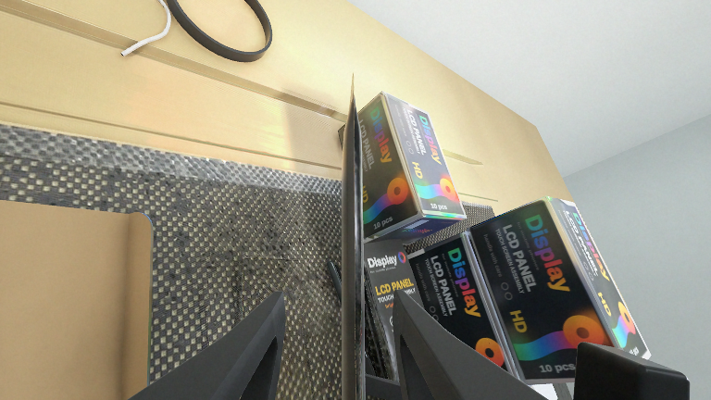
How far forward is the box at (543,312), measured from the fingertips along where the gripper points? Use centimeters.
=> It's 16.2 centimeters.
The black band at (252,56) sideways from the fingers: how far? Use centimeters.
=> 11.7 centimeters to the left, roughly.
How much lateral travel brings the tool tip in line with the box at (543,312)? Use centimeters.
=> Something like 20.8 centimeters to the right.
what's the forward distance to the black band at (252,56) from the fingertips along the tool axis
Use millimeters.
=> That'd be 382 millimeters.
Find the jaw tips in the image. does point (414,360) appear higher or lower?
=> Point (414,360) is lower in the image.
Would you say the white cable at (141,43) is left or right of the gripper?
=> Should be left.
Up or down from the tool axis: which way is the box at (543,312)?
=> It's down.
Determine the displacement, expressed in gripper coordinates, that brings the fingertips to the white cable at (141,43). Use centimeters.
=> It's 20.8 centimeters to the left, 9.1 centimeters up and 29.4 centimeters forward in the gripper's frame.
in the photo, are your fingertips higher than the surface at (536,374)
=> Yes.
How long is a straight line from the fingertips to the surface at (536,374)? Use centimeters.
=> The surface at (536,374) is 32.9 centimeters away.
